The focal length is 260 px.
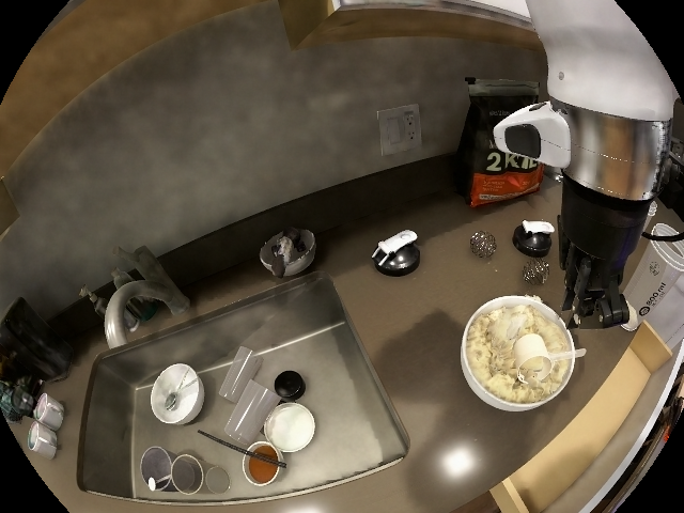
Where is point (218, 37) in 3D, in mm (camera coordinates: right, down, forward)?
(-237, -420, 327)

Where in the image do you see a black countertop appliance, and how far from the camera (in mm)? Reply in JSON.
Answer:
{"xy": [67, 355], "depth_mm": 421}

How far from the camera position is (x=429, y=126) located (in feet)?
1.92

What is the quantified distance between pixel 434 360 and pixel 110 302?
520 millimetres

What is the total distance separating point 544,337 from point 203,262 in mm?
708

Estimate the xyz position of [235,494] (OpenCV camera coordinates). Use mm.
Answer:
(-225, 502, 345)

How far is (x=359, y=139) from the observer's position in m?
0.56

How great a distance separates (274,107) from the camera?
1.492 ft

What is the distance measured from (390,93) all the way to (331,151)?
19.9 cm

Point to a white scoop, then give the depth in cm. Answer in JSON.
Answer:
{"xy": [524, 351], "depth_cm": 24.3}

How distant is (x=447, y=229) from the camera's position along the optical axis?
559 millimetres

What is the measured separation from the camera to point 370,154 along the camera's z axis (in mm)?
587

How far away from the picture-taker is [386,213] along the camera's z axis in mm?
655

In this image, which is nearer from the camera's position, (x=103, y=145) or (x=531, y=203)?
(x=103, y=145)

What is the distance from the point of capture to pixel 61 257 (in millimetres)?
411

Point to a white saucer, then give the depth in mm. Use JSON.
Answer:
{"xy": [288, 431], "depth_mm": 454}

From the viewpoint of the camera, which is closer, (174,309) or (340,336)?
(174,309)

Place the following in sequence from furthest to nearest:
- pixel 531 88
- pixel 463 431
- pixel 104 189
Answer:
pixel 531 88 > pixel 104 189 > pixel 463 431

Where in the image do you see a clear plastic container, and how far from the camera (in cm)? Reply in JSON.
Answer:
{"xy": [258, 413], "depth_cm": 44.0}

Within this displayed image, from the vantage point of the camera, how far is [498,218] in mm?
550

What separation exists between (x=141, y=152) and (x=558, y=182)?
1176mm
